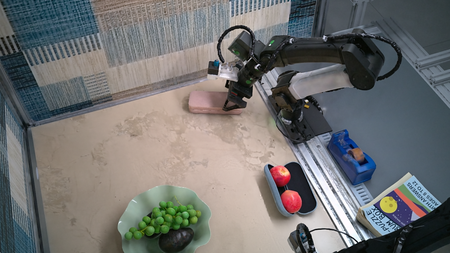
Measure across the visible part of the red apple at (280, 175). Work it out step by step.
Real size ≈ 5.4 cm
Opposite edges: (276, 166), (285, 184)
Apparent size = sqrt((285 - 276)^2 + (184 - 166)^2) = 20 px
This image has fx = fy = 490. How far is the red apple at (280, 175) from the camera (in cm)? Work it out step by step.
Depth = focal length * real size / apparent size = 490 * 5.4 / 20 = 132.3 cm
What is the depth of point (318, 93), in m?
1.565
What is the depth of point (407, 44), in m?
1.711
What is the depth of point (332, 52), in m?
1.206
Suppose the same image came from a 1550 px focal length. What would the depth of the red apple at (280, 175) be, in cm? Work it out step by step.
Depth = focal length * real size / apparent size = 1550 * 5.4 / 20 = 418.5 cm
